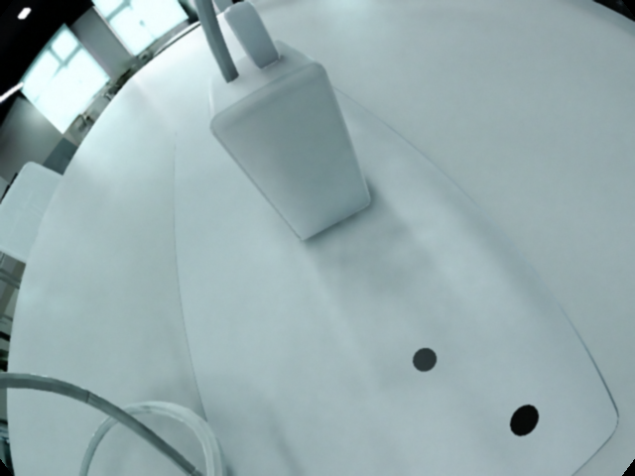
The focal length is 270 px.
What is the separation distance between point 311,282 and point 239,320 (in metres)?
0.028

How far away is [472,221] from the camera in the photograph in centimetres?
7.3

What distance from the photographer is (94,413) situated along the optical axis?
8.6cm

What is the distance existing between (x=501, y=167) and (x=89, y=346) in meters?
0.227

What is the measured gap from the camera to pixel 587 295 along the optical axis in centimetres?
4.8

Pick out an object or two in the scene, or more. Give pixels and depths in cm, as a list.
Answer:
- charging cable [182,414]: 5.0 cm
- white charger plug [300,173]: 6.7 cm

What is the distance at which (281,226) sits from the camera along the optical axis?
0.320 ft

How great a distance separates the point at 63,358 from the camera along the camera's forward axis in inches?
4.60

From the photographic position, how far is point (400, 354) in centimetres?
6.3

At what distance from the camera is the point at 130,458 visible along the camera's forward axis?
0.068 m

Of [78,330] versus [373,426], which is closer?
[373,426]

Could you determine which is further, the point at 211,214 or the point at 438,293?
the point at 211,214

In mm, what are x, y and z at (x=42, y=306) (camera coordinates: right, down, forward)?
(-303, 76, 173)

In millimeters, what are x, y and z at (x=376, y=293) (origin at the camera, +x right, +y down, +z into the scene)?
(17, 16, 73)

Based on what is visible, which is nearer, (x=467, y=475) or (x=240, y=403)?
(x=467, y=475)

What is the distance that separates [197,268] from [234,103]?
75mm

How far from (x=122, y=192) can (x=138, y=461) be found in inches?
7.84

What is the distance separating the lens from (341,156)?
6.7 centimetres
